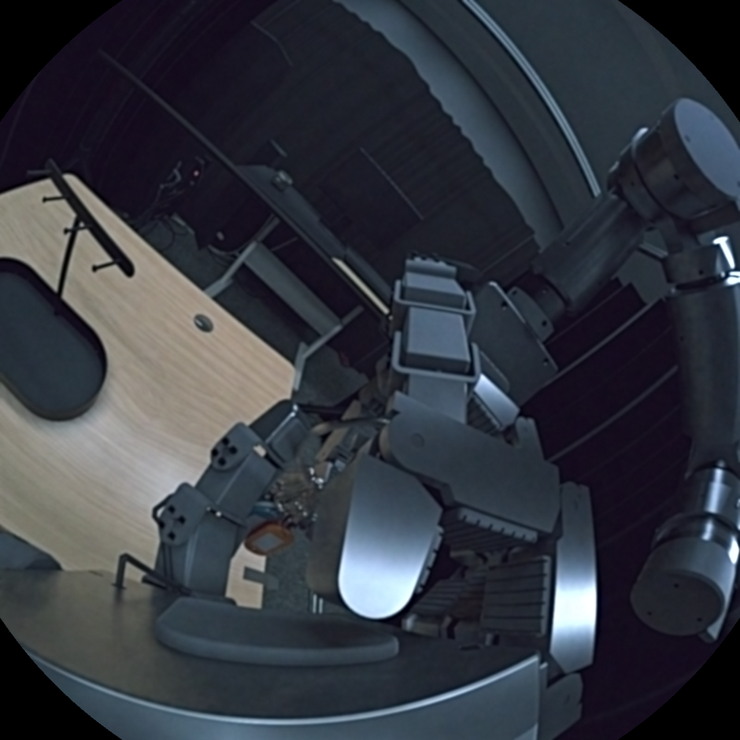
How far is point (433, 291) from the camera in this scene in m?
0.134

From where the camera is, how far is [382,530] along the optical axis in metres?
0.045

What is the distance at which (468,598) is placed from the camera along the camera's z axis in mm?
83

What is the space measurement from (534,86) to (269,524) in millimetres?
1557

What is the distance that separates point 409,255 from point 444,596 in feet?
0.632

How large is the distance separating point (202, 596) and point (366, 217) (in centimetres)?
182.1

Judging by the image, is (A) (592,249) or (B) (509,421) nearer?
(B) (509,421)

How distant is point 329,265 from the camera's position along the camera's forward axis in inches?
48.29

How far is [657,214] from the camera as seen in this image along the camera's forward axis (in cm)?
12.0

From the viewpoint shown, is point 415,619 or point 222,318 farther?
point 222,318

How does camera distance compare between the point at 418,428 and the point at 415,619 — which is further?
the point at 415,619

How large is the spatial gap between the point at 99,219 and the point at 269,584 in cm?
77.0

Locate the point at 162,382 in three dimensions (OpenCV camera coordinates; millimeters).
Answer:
(-333, 20, 415)

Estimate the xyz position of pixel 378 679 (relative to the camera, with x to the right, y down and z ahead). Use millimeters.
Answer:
(1, 49, 31)

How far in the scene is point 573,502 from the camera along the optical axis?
0.213 feet

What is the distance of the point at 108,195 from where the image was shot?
1065 millimetres

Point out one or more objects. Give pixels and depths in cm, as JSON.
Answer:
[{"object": "black peg stand", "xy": [49, 366], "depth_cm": 24.8}]

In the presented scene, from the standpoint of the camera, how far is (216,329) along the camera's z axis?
59.0 cm
